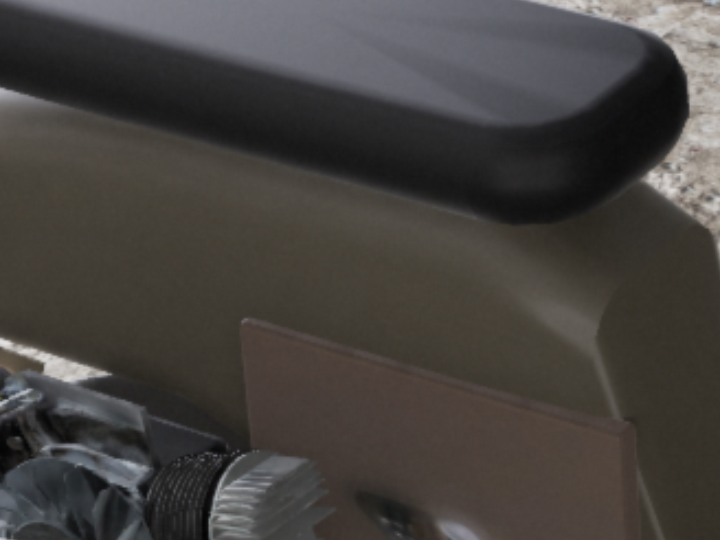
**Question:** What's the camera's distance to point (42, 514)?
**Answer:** 4.45 m

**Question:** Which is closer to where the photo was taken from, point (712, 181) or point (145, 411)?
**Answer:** Point (145, 411)

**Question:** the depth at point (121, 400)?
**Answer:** 4.47 m

